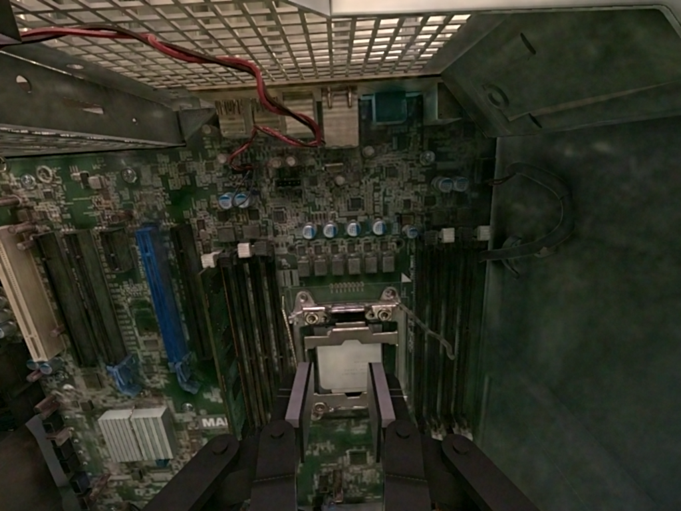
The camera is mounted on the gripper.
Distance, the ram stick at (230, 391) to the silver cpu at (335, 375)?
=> about 0.067 meters
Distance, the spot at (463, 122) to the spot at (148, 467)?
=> about 0.332 meters
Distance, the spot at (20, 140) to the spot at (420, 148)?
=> about 0.169 meters
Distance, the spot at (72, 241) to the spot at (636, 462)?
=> about 0.277 meters
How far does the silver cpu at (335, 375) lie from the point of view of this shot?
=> about 0.205 meters
